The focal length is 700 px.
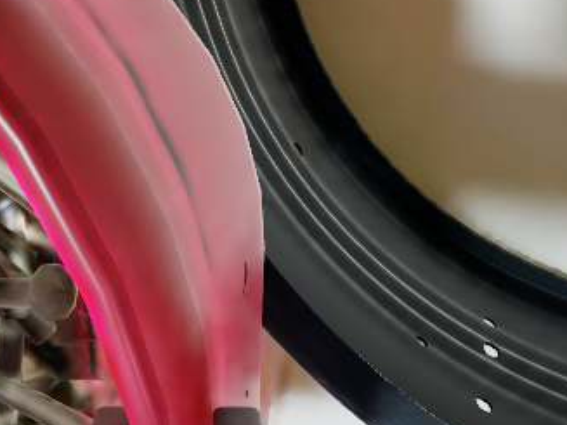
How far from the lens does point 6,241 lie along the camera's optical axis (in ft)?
0.340

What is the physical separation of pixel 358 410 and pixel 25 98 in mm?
146

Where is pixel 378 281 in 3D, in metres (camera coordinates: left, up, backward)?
(-0.031, -0.023, -0.236)

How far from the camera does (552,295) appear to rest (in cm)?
29.0

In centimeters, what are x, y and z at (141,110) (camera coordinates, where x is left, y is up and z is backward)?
(1.5, 1.0, -7.1)

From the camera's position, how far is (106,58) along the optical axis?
7.0 centimetres

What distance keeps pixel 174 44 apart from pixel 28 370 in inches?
2.40

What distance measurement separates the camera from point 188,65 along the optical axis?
92 mm

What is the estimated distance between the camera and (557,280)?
0.927 feet

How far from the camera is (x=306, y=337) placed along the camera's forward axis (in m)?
0.178

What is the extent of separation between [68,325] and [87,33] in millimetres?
58

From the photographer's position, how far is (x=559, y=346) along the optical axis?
0.851 feet

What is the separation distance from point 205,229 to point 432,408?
0.143m

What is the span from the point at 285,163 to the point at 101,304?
184 mm

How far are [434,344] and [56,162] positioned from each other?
0.639 ft

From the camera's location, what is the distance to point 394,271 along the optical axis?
9.76 inches

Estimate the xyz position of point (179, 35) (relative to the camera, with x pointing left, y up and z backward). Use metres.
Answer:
(0.015, 0.024, -0.096)

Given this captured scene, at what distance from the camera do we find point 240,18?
0.243 metres
